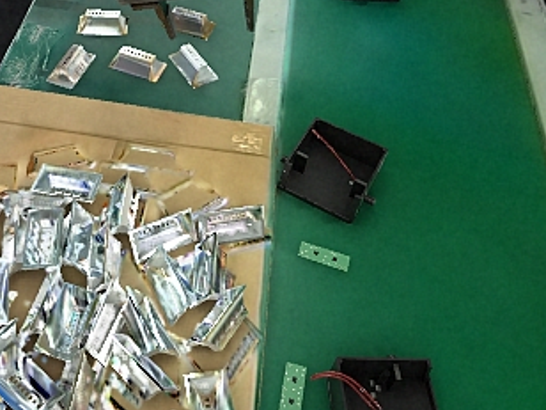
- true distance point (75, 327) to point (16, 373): 59mm.
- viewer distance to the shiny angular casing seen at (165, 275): 595mm.
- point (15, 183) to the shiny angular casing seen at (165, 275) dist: 186mm.
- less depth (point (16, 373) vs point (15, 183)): Point (16, 373).
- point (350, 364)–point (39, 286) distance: 274mm.
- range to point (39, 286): 572mm.
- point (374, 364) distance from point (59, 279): 271mm.
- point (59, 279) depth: 556mm.
